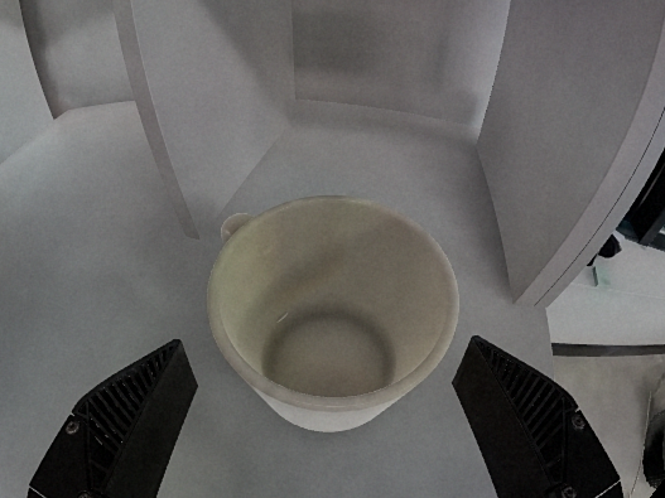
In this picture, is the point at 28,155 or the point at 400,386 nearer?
the point at 400,386

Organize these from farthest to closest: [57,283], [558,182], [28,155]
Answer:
[28,155] → [57,283] → [558,182]

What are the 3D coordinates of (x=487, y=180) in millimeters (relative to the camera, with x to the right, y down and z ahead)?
(175, -73, 292)

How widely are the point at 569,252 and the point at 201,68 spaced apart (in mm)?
276

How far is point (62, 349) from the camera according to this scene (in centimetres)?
14.8

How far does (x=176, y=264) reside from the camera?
0.688ft

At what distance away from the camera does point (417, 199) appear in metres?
0.27

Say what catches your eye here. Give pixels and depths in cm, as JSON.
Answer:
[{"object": "cream cup", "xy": [328, 362], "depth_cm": 16.3}]

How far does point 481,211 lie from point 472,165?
8.5cm

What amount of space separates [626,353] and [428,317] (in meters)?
1.57

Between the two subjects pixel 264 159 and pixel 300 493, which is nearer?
pixel 300 493

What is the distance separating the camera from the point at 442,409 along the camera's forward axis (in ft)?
0.48

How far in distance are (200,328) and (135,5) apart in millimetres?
201

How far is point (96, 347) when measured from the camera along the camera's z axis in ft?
0.51

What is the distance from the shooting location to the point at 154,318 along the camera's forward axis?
0.18 m

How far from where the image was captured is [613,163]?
9.4 centimetres

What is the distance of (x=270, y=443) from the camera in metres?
0.13

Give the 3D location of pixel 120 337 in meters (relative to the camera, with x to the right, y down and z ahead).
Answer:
(-0.149, 0.066, 0.164)
